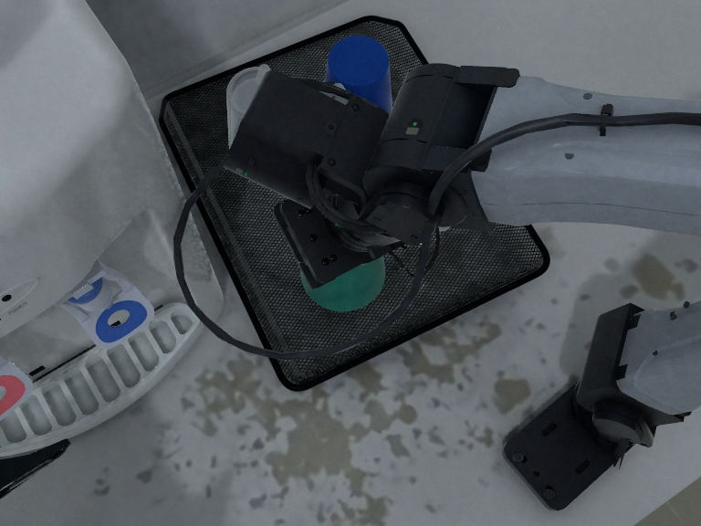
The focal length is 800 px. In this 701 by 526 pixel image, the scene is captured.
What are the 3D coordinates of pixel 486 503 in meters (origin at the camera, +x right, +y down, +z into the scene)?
(0.117, 0.206, 0.686)

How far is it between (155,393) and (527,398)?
1.093ft

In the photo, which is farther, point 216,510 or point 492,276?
point 492,276

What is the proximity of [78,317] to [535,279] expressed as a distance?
418 mm

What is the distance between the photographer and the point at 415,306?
0.753 m

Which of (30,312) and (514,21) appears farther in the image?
(514,21)

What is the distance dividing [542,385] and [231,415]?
0.921 feet

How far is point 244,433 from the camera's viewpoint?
2.316 ft

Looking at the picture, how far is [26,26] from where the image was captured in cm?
41.6

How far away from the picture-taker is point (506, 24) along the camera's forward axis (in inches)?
34.54

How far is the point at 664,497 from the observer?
0.690 metres

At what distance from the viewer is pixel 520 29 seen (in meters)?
0.875

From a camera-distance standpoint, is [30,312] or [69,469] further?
[69,469]

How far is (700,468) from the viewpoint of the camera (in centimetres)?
70.0

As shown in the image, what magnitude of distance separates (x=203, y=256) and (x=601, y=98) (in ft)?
1.184

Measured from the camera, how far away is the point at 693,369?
499 millimetres

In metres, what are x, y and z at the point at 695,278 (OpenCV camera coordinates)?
(0.329, 0.015, 0.767)
